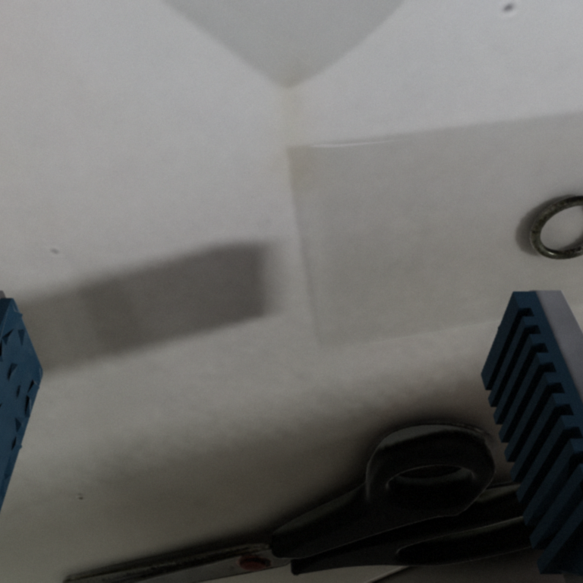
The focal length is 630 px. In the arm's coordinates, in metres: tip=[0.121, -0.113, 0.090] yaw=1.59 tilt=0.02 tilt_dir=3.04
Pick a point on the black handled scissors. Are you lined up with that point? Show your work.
Black handled scissors: at (330, 536)
Going straight down, the gripper lands at: (265, 223)
Offset right in the picture ≈ 0.022 m
Offset up in the picture ≈ -0.132 m
Picture right, in the arm's axes = (cos(yaw), sin(yaw)) = (cos(1.59), sin(1.59)) = (-0.019, 1.000)
Picture up, in the arm's axes = (-sin(yaw), cos(yaw)) = (-1.000, -0.019)
Move = offset right · picture right + offset up · picture up = 0.022 · (-0.019, 1.000) + (-0.132) · (-1.000, -0.019) = (0.132, 0.025) m
New position = tip + move = (0.121, -0.113) + (0.132, 0.025) = (0.253, -0.088) m
Distance to move = √(0.132² + 0.025²) = 0.134 m
Lined up (within 0.02 m)? 0.134 ≥ 0.02, so no
